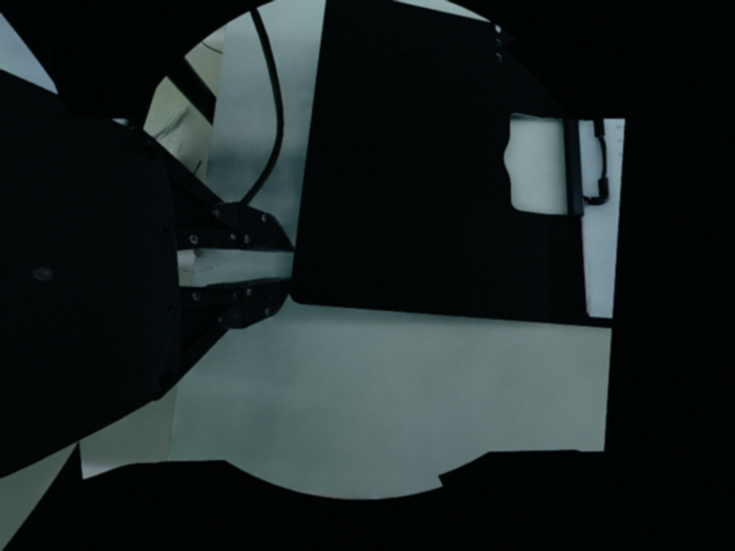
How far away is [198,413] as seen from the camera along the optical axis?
213mm

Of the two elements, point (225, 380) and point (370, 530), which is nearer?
point (370, 530)

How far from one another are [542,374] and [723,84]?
262 mm

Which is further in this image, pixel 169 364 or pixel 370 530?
pixel 169 364

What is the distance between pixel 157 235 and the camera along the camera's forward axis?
66 mm

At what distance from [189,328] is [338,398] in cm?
15.1

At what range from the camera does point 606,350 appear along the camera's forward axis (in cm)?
20.5

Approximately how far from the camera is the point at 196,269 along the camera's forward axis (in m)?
0.234

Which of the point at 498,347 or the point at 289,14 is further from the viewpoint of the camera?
the point at 289,14

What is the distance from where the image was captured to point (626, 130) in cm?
1.1

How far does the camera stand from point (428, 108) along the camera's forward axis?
223 mm

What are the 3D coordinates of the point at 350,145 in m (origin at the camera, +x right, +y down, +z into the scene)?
(-0.016, -0.121, 0.208)

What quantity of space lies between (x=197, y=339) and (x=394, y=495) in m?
0.215

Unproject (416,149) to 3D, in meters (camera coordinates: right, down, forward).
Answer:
(0.048, -0.122, 0.216)

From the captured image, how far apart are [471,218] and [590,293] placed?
129 millimetres

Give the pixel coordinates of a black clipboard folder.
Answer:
(401, 241)

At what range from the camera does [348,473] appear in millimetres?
200

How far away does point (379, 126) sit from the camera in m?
0.214
